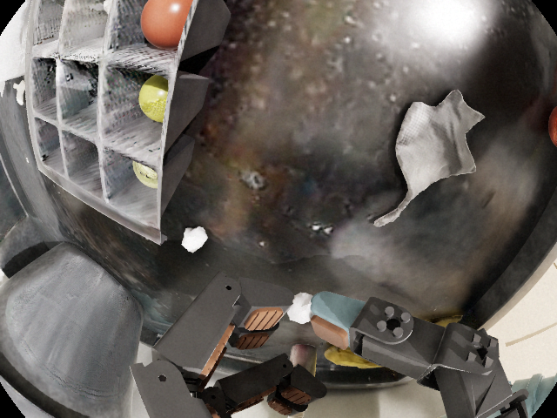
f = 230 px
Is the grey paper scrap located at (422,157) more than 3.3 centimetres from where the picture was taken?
Yes
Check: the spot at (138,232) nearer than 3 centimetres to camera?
No
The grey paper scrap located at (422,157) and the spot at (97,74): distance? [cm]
13.2 centimetres
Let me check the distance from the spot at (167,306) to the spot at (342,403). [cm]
27.2 centimetres
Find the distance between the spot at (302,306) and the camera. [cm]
9.5 centimetres
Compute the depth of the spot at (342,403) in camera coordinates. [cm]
22.8 centimetres
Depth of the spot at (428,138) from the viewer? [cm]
7.1 centimetres
